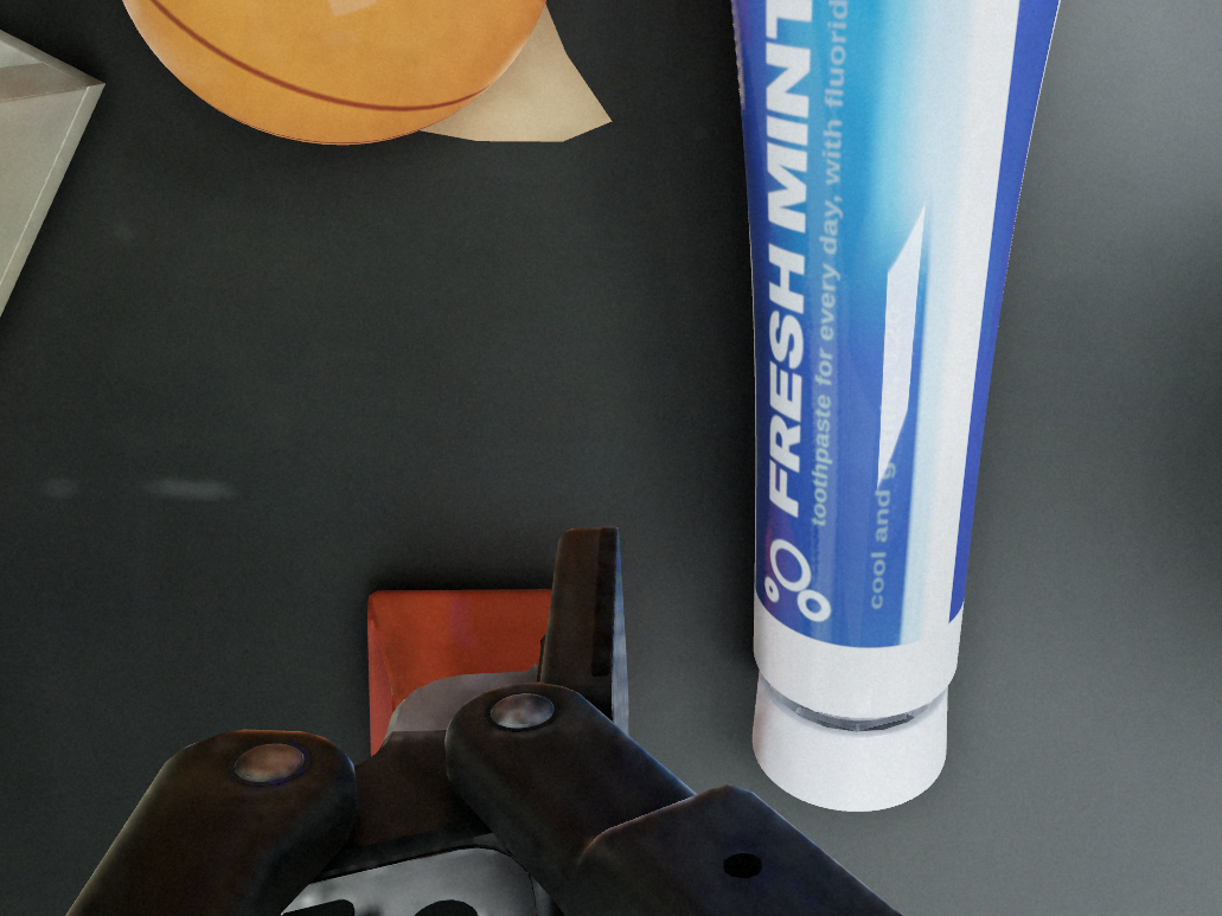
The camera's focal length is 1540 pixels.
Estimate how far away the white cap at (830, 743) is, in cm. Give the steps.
Actual size ≈ 3.2 cm
Opposite edges: (752, 737), (945, 752)
Apparent size = √((945 − 752)² + (752 − 737)²) = 194 px
Depth = focal length × actual size ÷ apparent size = 1540 × 3.2 ÷ 194 = 25.4 cm
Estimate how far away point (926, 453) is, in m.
0.22
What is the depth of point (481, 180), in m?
0.26
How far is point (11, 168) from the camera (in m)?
0.23
